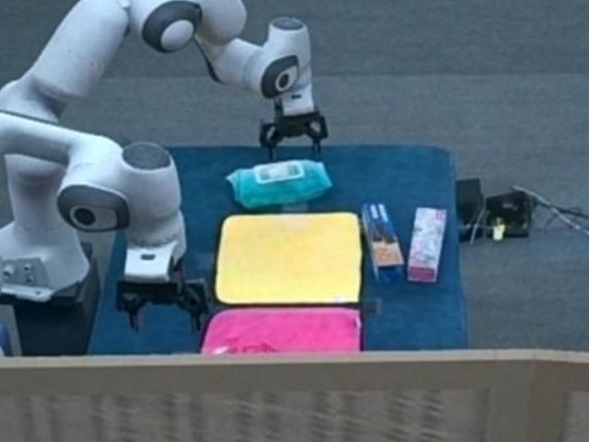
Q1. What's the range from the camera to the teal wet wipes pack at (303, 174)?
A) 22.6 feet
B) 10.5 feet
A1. B) 10.5 feet

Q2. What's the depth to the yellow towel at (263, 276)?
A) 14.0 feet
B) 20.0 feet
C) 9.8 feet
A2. C) 9.8 feet

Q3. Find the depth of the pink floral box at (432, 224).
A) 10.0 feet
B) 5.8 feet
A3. A) 10.0 feet

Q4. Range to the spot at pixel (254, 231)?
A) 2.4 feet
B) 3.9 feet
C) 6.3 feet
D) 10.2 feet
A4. D) 10.2 feet

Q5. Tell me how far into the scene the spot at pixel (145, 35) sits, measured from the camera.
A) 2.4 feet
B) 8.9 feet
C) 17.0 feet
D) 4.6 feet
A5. B) 8.9 feet

